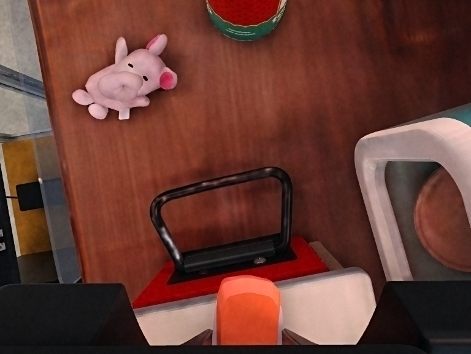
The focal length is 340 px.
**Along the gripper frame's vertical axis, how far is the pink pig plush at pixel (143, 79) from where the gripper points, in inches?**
up by 3.4 inches

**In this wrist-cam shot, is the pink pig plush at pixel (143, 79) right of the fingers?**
no

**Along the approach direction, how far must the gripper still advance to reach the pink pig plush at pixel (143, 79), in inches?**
6.0 inches

